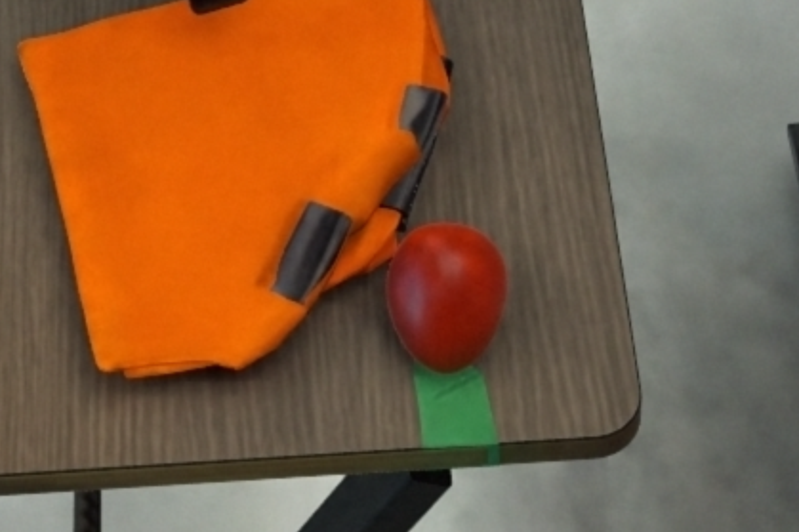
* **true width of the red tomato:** 4.0 centimeters.
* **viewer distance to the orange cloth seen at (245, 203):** 93.9 centimeters.
